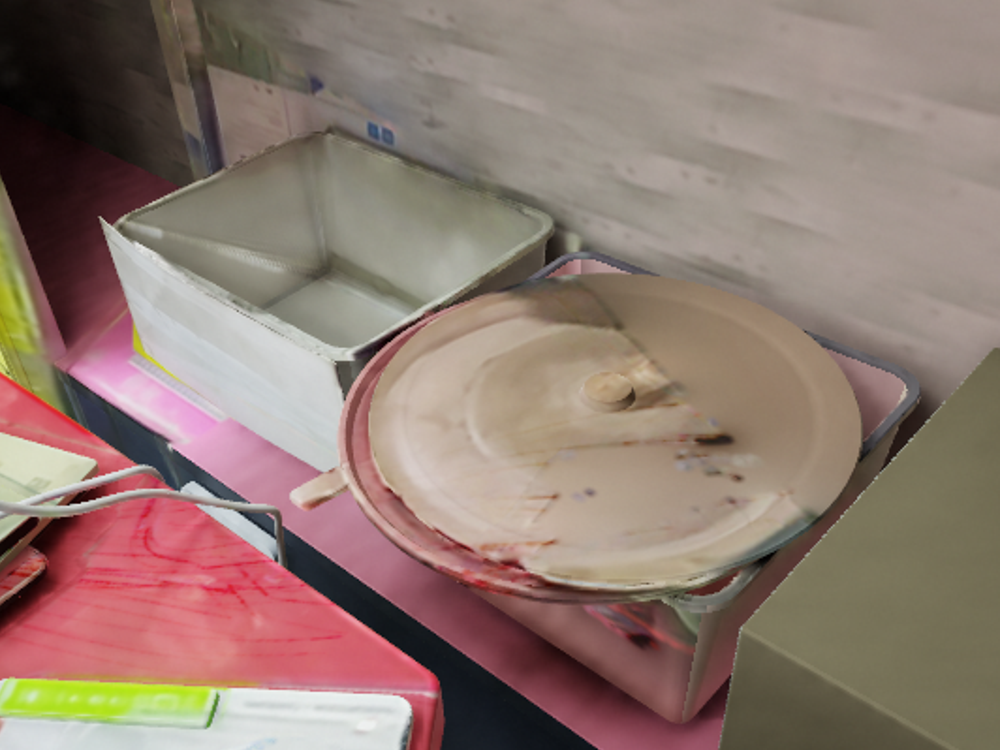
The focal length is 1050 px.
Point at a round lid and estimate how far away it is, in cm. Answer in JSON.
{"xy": [608, 369], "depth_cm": 50.4}
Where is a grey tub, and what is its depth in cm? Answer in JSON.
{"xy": [297, 241], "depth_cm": 77.6}
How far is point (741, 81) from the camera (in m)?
0.499
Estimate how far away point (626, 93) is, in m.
0.550
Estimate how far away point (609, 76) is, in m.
0.551
